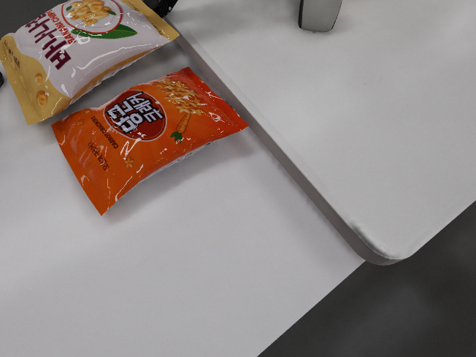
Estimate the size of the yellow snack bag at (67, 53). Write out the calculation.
Real size: about 22.9 cm
Edge pixels: (11, 86), (148, 7)
Size in the image = sqrt((148 - 11)^2 + (86 - 7)^2) = 158 px
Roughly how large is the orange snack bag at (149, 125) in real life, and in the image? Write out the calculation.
Real size: about 21.7 cm
Edge pixels: (73, 172), (210, 88)
Size in the image = sqrt((210 - 73)^2 + (172 - 88)^2) = 161 px
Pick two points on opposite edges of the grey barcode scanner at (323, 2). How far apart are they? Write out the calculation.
Real size: about 6.8 cm
Edge pixels: (300, 2), (341, 2)
Size in the image = 341 - 300 = 41 px
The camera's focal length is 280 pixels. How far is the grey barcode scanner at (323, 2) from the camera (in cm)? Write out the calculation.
Depth = focal length * real size / size in the image = 280 * 6.8 / 41 = 46.4 cm
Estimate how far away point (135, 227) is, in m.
0.331
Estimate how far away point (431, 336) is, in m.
0.969
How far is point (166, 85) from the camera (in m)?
0.384
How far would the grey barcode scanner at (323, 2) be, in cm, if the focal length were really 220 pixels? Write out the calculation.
Depth = focal length * real size / size in the image = 220 * 6.8 / 41 = 36.5 cm
